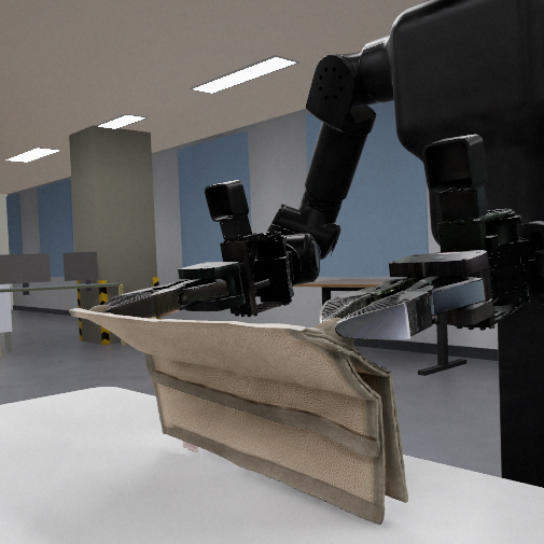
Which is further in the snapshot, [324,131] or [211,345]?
[324,131]

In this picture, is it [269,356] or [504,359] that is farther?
[504,359]

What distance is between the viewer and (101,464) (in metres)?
0.665

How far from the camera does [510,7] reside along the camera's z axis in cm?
75.3

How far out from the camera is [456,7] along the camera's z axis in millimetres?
808

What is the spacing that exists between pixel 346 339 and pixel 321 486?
6.84 inches

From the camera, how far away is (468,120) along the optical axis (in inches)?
32.12

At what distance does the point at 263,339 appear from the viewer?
43.7 cm

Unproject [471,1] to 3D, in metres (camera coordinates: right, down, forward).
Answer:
(0.261, -0.353, 0.791)

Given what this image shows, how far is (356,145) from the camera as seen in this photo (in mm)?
1062

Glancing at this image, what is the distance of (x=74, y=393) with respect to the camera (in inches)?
41.59

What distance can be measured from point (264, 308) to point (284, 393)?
276 mm

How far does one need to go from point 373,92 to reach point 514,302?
0.503m

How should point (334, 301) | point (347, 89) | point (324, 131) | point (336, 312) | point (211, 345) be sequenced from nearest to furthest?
point (336, 312), point (334, 301), point (211, 345), point (347, 89), point (324, 131)

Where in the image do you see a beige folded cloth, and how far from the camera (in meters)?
(252,412), 0.576 meters

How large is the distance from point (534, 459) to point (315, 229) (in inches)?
21.36

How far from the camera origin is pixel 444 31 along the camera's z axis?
82.4cm

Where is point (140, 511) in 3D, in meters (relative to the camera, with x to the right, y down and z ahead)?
(-0.116, 0.210, 0.533)
